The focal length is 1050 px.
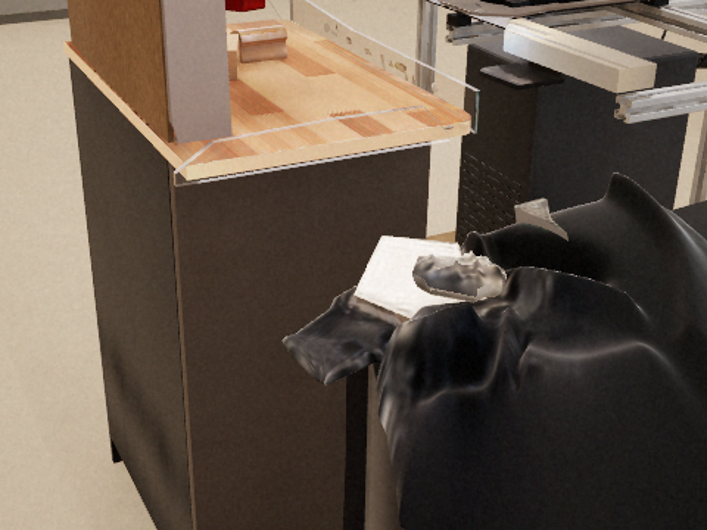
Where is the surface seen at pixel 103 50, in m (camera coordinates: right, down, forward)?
(-0.227, -0.195, 0.952)

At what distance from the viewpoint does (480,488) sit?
0.460m

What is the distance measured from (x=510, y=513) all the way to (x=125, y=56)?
58.3cm

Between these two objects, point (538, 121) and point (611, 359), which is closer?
point (611, 359)

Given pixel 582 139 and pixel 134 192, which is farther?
pixel 582 139

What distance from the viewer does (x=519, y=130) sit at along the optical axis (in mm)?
1299

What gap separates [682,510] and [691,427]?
54 millimetres

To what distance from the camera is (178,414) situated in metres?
0.962

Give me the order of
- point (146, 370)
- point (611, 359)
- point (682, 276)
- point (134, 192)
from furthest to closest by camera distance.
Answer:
1. point (146, 370)
2. point (134, 192)
3. point (682, 276)
4. point (611, 359)

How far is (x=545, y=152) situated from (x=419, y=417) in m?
0.845

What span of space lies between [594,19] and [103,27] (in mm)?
568

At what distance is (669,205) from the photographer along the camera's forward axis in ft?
4.700

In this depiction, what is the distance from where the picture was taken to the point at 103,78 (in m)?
0.973

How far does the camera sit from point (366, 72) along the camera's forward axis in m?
1.005

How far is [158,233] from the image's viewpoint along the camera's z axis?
903 mm

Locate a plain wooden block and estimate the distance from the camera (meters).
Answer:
[268,43], 1.031 meters

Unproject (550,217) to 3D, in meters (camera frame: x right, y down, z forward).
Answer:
(0.127, -0.031, 0.684)

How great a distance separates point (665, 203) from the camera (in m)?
1.427
